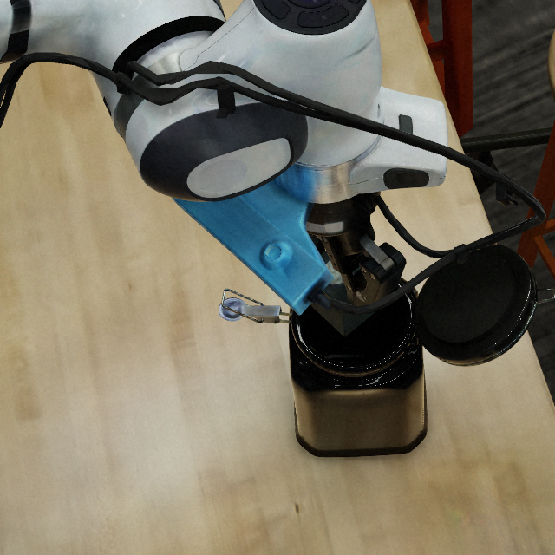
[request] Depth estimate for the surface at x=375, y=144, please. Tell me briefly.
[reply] About 105 cm.
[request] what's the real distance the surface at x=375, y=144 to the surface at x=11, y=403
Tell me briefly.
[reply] Somewhere around 58 cm.
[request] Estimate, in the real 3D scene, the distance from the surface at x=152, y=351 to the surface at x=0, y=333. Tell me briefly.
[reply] Around 15 cm, point to point.
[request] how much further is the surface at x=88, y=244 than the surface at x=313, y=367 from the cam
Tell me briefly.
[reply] 25 cm behind.
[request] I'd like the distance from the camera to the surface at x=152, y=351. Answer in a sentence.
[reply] Its depth is about 150 cm.
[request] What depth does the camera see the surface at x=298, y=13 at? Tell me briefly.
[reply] 94 cm or so.
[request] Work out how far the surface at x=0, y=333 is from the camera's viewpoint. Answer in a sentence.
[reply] It's 152 cm away.
